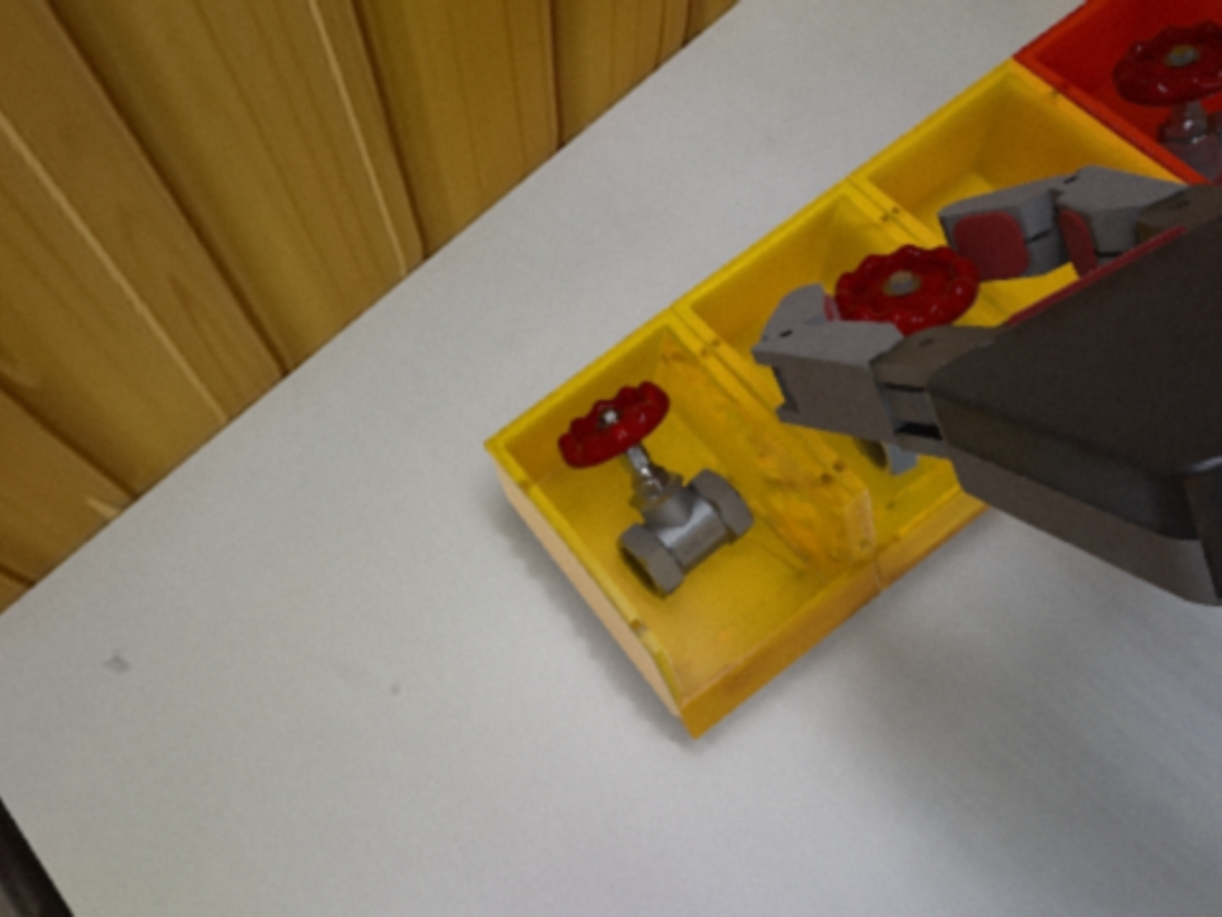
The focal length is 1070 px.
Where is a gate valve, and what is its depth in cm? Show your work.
Pixel: (665, 513)
Endpoints: (593, 406), (705, 560)
Size in the image = √((705 − 593)² + (560 − 406)²) = 190 px
Real size ≈ 9.8 cm
Depth = focal length × real size / size in the image = 1070 × 9.8 / 190 = 55.2 cm
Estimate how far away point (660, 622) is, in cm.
56.5
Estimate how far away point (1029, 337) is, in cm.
33.1
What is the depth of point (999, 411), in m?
0.301
